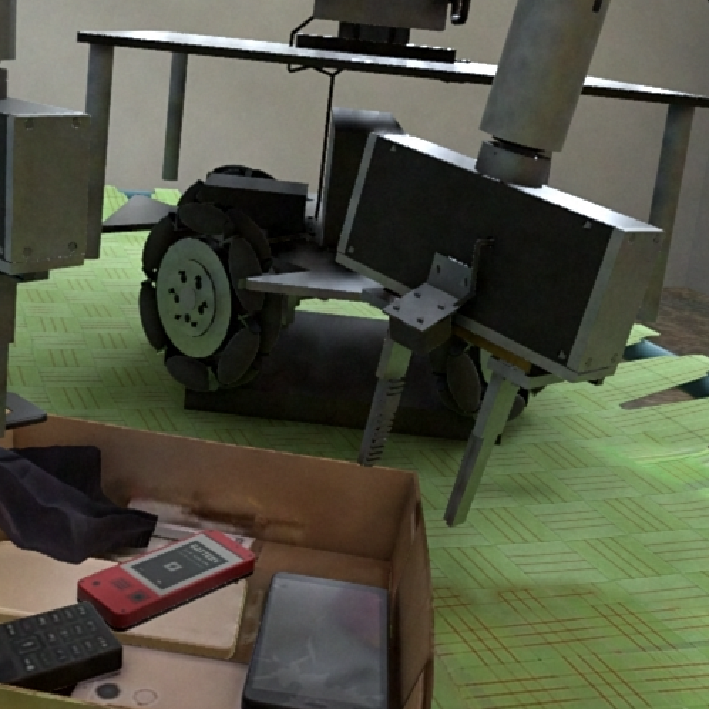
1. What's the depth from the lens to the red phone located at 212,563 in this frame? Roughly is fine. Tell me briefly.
Depth: 67 cm.
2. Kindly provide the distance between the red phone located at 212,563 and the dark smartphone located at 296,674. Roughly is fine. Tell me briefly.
Approximately 12 cm.
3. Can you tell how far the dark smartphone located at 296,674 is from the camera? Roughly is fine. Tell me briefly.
58 cm.
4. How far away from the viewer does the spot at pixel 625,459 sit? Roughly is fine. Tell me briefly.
Approximately 100 cm.
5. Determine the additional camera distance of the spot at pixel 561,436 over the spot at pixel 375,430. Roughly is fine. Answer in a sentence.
The gap is 43 cm.
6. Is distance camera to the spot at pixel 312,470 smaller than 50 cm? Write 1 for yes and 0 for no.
0
